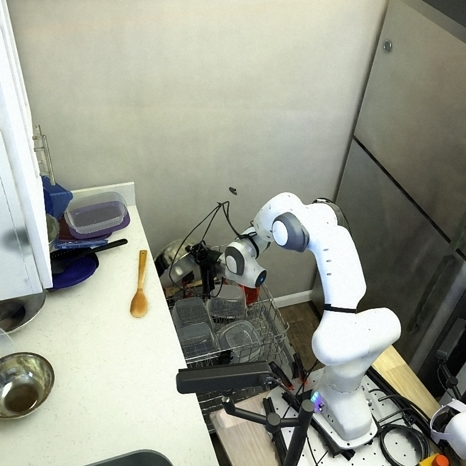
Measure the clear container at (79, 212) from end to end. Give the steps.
Physical size ≈ 22.5 cm
Endpoints: (66, 220), (126, 204)
Size in pixels = √((126 − 66)² + (220 − 204)²) = 62 px
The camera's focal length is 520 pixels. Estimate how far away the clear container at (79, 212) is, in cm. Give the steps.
Depth = focal length × physical size / size in pixels = 520 × 22.5 / 62 = 188.7 cm
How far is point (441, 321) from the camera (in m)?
1.949
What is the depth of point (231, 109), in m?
1.952
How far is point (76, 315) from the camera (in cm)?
168.2
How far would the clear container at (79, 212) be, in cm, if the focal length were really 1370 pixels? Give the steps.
Depth = focal length × physical size / size in pixels = 1370 × 22.5 / 62 = 497.2 cm
